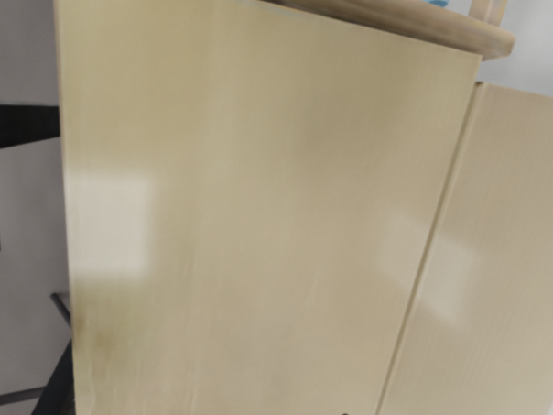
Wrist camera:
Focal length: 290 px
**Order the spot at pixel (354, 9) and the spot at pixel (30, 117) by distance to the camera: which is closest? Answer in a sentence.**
Of the spot at pixel (354, 9) and the spot at pixel (30, 117), nearest the camera position is the spot at pixel (354, 9).

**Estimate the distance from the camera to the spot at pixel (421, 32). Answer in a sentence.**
The photo places the spot at pixel (421, 32) at a depth of 31 cm.

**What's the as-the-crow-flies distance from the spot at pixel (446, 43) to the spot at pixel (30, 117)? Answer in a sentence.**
The straight-line distance between the spot at pixel (446, 43) and the spot at pixel (30, 117) is 48 cm.

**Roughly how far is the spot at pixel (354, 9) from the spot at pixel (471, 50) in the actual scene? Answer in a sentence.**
Measured point to point, the spot at pixel (354, 9) and the spot at pixel (471, 50) are 16 cm apart.

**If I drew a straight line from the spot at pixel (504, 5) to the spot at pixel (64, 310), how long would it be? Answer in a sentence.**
Going straight from the spot at pixel (504, 5) to the spot at pixel (64, 310) covers 125 cm.

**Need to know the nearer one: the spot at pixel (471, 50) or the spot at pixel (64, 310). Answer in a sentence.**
Comparing how far the spot at pixel (471, 50) and the spot at pixel (64, 310) are from the camera, the nearer is the spot at pixel (471, 50).

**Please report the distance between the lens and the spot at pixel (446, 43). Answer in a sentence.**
In this image, the depth of the spot at pixel (446, 43) is roughly 33 cm.

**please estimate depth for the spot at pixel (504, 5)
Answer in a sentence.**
Measured from the camera, the spot at pixel (504, 5) is 34 cm away.

